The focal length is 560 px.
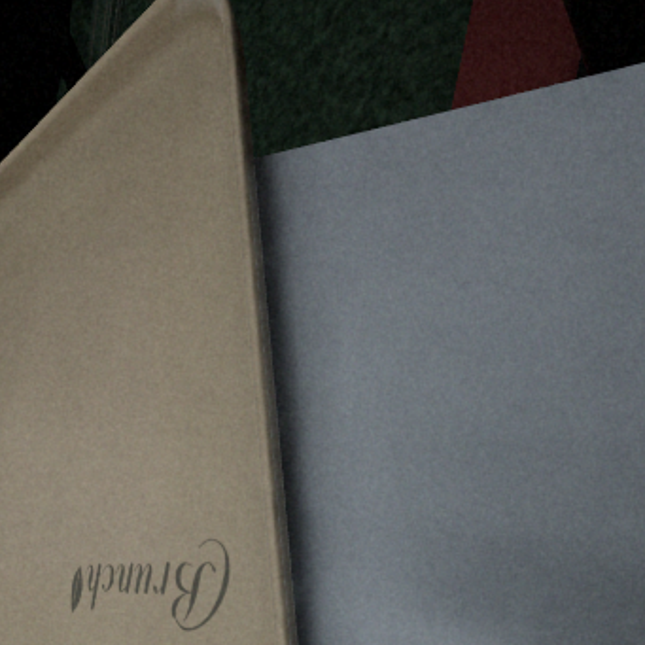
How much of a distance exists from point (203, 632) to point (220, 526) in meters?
0.038

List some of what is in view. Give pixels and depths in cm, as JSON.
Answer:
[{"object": "beige plastic serving tray", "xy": [42, 390], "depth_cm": 24.9}]

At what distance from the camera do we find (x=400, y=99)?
3.109ft

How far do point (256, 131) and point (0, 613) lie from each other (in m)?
0.968

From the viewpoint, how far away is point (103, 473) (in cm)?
21.4

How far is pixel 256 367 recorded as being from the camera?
0.556 feet

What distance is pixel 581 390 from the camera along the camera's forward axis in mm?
141

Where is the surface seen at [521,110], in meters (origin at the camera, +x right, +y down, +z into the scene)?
(0.042, -0.045, 0.166)

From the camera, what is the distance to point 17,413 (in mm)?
258

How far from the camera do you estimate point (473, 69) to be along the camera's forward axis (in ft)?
2.834

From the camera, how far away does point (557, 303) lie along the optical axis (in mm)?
149

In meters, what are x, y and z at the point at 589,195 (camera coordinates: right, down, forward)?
(0.054, -0.023, 0.153)

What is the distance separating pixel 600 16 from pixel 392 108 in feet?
1.116

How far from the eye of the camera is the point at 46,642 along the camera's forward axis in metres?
0.210
